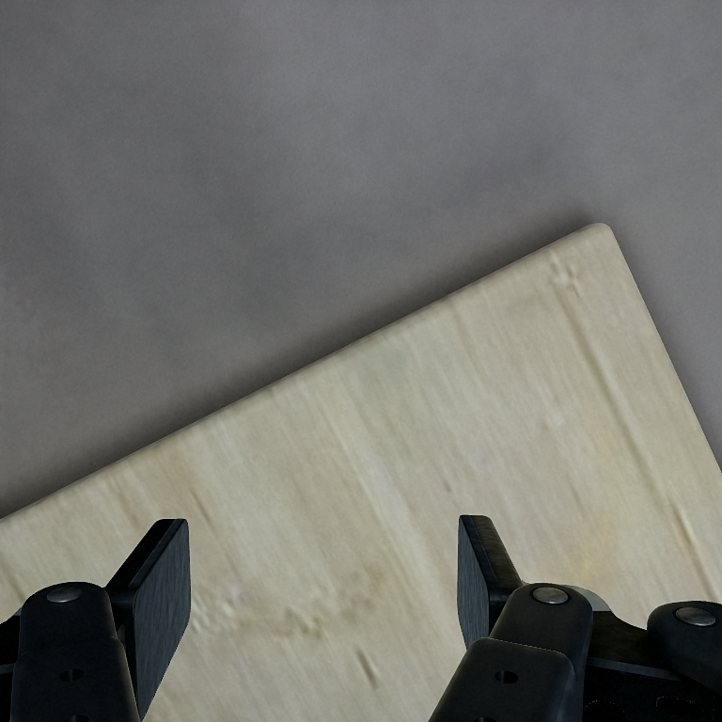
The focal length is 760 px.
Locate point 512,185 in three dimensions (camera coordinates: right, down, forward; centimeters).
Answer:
(4.9, -5.6, 24.3)

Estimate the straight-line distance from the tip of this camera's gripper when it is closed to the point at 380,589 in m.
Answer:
0.10

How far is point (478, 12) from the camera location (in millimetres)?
237

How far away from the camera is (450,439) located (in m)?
0.24

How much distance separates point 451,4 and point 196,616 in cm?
21.0

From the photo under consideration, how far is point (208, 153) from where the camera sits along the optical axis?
24.2 cm

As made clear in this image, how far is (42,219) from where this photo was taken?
244 millimetres

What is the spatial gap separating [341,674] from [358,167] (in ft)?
0.54

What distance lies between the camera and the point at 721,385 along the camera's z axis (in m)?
0.25

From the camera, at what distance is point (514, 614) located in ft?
0.34

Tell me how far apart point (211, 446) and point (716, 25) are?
0.21m

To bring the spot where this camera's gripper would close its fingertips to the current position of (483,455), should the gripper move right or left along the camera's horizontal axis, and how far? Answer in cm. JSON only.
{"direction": "right", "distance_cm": 4.6}

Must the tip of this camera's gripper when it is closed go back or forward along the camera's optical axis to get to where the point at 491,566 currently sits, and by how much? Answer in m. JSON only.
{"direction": "back", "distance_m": 0.033}

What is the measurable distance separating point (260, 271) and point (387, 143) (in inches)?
2.27

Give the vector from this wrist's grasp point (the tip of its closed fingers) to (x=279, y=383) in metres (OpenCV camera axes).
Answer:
(-0.018, -0.033, 0.080)

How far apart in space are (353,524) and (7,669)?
0.15m

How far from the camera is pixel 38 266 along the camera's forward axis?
0.25 meters

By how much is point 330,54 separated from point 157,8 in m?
0.06

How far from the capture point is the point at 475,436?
9.41 inches

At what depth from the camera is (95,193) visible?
0.24 meters

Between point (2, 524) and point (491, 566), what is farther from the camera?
point (2, 524)

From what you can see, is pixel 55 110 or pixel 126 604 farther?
pixel 55 110

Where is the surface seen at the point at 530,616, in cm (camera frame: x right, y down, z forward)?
(2.3, 3.4, 10.2)

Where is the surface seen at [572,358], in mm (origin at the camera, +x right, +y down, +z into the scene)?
(66, -1, 236)
